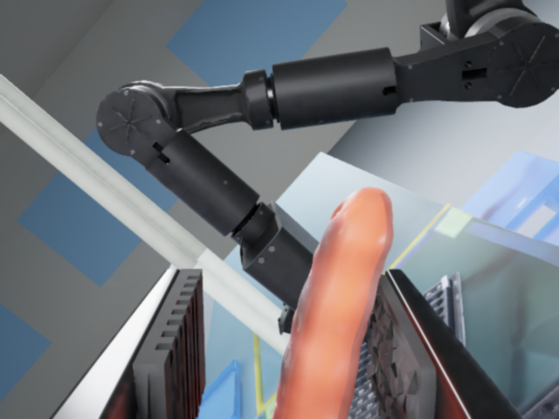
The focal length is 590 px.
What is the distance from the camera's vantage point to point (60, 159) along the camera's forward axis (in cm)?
90.6

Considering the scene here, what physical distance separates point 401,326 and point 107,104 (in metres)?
0.44

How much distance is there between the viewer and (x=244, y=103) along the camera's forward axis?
0.52 metres

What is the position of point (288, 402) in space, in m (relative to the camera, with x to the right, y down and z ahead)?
(0.001, 0.030, 0.091)

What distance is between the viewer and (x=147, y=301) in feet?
0.31

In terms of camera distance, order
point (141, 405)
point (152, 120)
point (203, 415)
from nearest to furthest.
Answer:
point (141, 405)
point (152, 120)
point (203, 415)

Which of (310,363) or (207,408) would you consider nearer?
(310,363)

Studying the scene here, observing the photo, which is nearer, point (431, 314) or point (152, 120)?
point (431, 314)

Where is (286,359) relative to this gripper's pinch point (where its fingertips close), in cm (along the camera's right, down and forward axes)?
(0.0, 0.0, -2.4)

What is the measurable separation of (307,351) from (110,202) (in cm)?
87.5

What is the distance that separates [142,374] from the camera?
75 millimetres

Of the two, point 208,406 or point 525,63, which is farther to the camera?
point 208,406

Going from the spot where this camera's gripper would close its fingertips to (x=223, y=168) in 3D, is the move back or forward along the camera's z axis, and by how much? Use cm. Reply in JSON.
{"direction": "forward", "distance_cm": 38.1}

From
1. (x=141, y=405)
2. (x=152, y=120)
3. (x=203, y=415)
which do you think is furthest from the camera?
(x=203, y=415)

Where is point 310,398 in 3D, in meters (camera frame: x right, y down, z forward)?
(0.005, 0.029, 0.089)

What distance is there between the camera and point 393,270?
111 millimetres

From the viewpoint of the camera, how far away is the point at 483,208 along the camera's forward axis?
1.62m

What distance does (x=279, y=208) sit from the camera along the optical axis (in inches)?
21.89

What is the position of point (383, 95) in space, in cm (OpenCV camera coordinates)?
(8.8, -9.7, 49.9)

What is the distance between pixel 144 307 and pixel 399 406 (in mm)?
42

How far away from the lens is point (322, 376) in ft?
0.29

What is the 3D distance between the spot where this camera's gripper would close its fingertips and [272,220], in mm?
386

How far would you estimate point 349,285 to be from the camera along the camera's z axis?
85 mm

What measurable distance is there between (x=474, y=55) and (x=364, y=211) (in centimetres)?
46.0

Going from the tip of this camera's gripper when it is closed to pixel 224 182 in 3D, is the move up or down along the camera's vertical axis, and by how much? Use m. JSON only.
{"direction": "up", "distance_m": 0.045}

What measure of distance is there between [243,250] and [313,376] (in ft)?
1.41

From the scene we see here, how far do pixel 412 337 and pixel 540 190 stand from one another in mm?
1481
